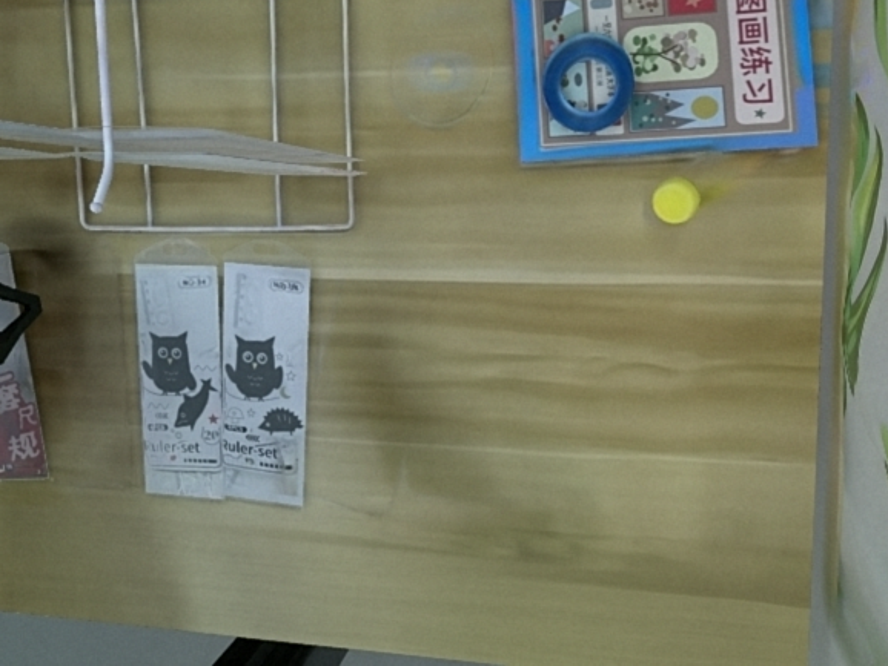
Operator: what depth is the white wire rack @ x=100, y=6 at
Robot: About 319 mm from the camera.
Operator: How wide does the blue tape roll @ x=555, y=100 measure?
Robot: Something like 68 mm.
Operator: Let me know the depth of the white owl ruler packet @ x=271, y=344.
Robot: 628 mm, roughly.
